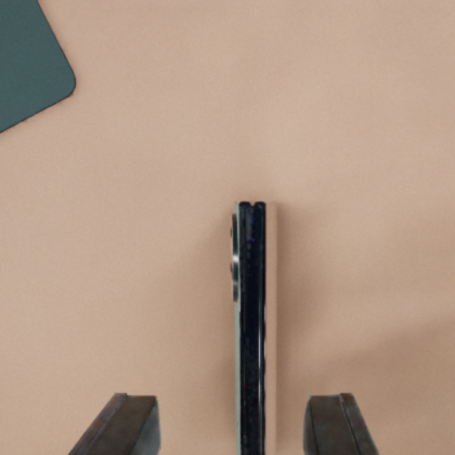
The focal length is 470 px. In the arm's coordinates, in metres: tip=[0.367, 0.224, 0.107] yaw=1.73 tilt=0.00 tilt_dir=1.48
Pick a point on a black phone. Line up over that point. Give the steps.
Black phone: pixel (260, 278)
Where the gripper would land: (241, 362)
Offset right in the picture: about 0.009 m
Offset up in the picture: about 0.040 m
Picture right, in the arm's axes = (cos(yaw), sin(yaw)) = (cos(1.73), sin(1.73)) = (-0.159, 0.987)
Picture up, in the arm's axes = (-sin(yaw), cos(yaw)) = (-0.987, -0.159)
Move = offset right * picture right + offset up * picture up = 0.009 * (-0.159, 0.987) + 0.040 * (-0.987, -0.159) = (-0.041, 0.003) m
New position = tip + move = (0.367, 0.224) + (-0.041, 0.003) = (0.326, 0.227) m
Length of the move = sqrt((-0.041)^2 + 0.003^2) = 0.041 m
Lined up before moving (within 0.02 m)? 0.041 >= 0.02, so no
